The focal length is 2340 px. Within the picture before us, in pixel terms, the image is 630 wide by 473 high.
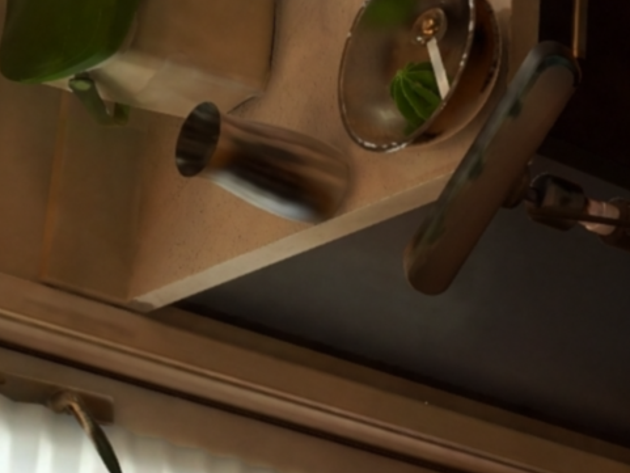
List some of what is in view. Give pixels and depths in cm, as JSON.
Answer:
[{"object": "tall metal container", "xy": [279, 174], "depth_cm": 227.1}]

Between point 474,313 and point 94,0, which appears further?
point 474,313

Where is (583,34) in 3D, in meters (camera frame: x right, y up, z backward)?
(0.255, 0.191, -2.215)

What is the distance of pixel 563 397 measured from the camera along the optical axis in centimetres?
287.7

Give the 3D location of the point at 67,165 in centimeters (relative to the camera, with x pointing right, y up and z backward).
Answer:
(-27.3, 7.8, -260.1)

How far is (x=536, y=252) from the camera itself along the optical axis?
7.949 feet

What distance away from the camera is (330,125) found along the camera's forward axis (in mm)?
2378

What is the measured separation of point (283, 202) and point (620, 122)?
33.7 cm

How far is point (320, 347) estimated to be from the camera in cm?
276.5

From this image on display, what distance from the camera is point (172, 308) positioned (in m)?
2.665

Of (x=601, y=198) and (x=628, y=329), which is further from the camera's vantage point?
(x=628, y=329)

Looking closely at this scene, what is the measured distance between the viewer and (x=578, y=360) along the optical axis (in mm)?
2742

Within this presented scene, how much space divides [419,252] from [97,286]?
1183 mm

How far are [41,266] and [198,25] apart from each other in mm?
336

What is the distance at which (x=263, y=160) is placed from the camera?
7.423 ft

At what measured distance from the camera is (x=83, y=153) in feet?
8.587

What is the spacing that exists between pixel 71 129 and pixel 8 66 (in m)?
0.165
